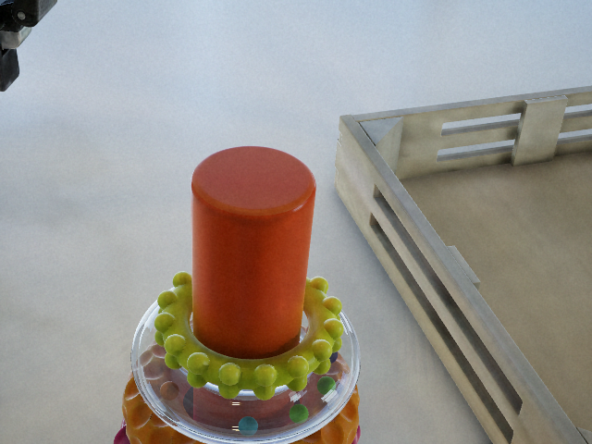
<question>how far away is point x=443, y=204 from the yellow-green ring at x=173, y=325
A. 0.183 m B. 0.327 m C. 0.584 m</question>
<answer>B</answer>
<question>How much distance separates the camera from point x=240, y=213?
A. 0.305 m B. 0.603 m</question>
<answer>A</answer>
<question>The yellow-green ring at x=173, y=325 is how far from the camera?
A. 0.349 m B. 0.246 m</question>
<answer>A</answer>
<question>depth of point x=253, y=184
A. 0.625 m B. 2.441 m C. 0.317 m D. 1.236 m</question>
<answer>C</answer>
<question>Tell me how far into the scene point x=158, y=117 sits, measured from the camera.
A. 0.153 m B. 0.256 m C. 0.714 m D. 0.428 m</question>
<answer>C</answer>
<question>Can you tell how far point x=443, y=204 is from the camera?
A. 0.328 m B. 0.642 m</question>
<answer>B</answer>
